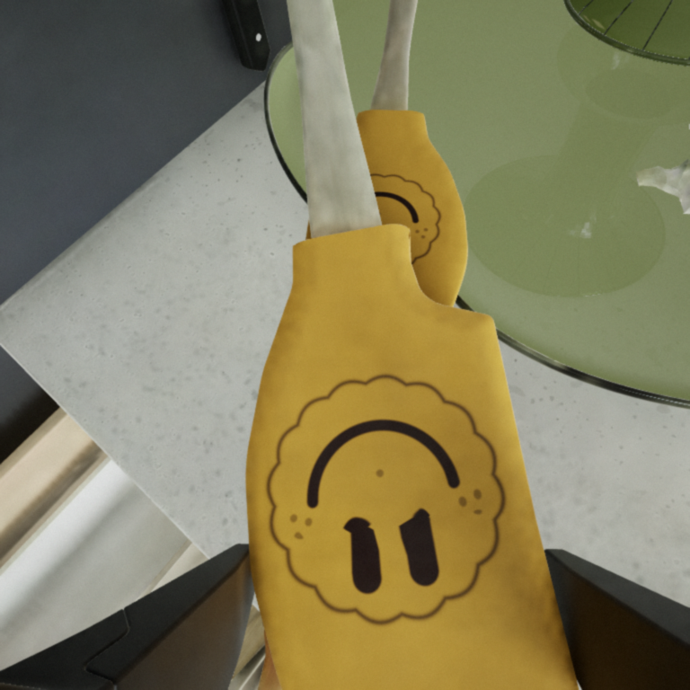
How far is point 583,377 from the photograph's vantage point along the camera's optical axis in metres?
0.122

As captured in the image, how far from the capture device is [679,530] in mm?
211

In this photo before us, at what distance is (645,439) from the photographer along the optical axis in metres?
0.229

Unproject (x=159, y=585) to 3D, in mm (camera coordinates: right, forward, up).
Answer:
(-131, 331, -170)

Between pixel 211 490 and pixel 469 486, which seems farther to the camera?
pixel 211 490

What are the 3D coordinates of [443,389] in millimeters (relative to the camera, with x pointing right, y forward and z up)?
(21, 102, -10)

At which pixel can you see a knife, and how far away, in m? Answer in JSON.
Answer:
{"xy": [252, 56], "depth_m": 0.329}

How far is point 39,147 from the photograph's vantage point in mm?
274

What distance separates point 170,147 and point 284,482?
1.048 ft

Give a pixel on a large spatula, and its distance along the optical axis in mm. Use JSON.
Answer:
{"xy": [461, 572], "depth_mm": 91}

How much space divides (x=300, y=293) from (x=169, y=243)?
23.5 cm

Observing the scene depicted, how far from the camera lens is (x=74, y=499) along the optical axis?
14.22 inches

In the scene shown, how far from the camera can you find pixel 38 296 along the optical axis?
307mm

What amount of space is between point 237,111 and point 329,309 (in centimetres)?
31.7

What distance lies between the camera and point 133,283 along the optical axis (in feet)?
0.994

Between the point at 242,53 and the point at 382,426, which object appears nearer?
the point at 382,426

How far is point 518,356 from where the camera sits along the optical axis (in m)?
0.254

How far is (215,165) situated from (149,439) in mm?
202
